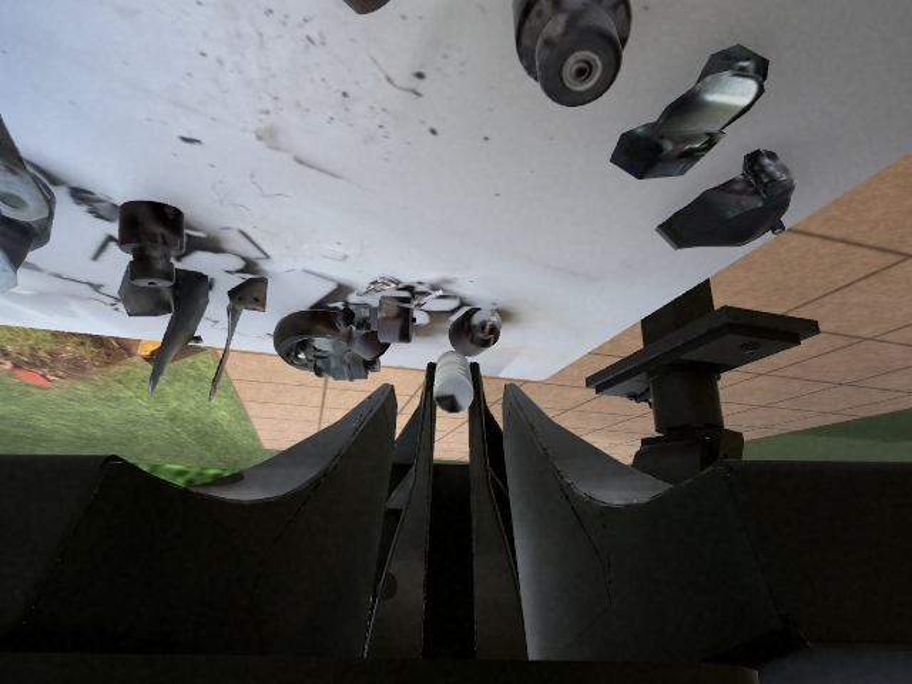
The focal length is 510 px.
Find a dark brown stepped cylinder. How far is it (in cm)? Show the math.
Position in the image: (158, 238)
Edges: (151, 201), (151, 286)
Apparent size = 286 - 201 = 85 px
Physical size ≈ 4.8 cm
Depth = focal length · physical size / apparent size = 510 · 4.8 / 85 = 28.8 cm
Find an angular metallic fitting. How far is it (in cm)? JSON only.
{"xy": [687, 138], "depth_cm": 20.2}
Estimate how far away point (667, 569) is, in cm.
4.0
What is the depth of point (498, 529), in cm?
17.8
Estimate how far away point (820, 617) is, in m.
0.026
